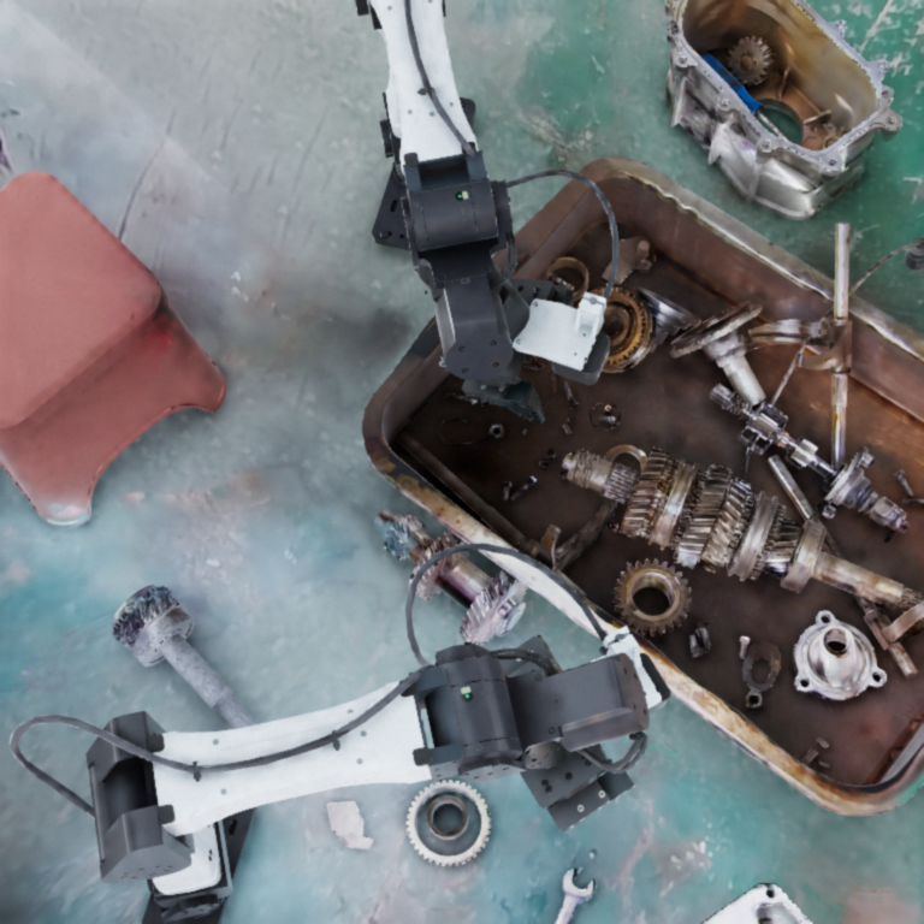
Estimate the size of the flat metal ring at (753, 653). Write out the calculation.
Real span ≈ 5.2 cm
Edge pixels: (753, 690), (769, 641)
Span in the image = √((769 - 753)² + (690 - 641)²) = 52 px
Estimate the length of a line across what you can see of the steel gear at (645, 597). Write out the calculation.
Real span ≈ 7.6 cm
Edge pixels: (613, 597), (691, 597)
Span in the image = 691 - 613 = 78 px
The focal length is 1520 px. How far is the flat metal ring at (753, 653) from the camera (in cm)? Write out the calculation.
Distance = focal length · real span / span in the image = 1520 · 5.2 / 52 = 152.0 cm
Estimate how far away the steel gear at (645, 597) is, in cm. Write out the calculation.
Distance = focal length · real span / span in the image = 1520 · 7.6 / 78 = 148.1 cm
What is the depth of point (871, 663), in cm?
148.1
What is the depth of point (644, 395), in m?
1.610
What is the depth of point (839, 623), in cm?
149.7
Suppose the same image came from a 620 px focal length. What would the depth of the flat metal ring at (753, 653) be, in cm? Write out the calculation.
Distance = focal length · real span / span in the image = 620 · 5.2 / 52 = 62.0 cm
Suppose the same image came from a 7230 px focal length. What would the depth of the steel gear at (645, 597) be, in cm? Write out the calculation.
Distance = focal length · real span / span in the image = 7230 · 7.6 / 78 = 704.5 cm
